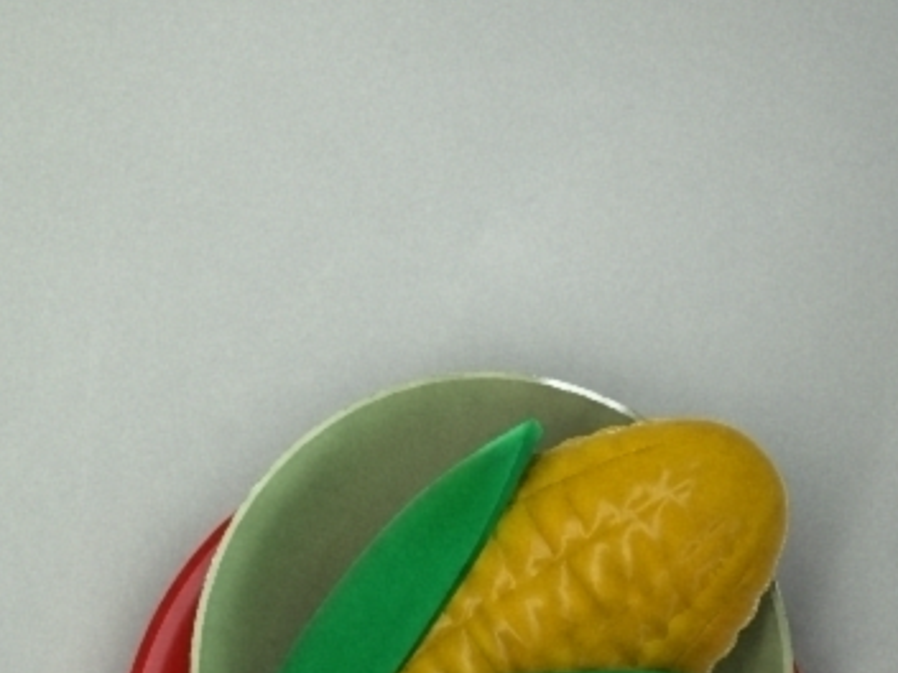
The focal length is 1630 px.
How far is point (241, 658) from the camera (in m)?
0.24
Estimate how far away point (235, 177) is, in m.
0.31
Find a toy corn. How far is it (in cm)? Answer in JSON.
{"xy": [616, 590], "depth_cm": 20.2}
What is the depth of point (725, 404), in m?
0.27
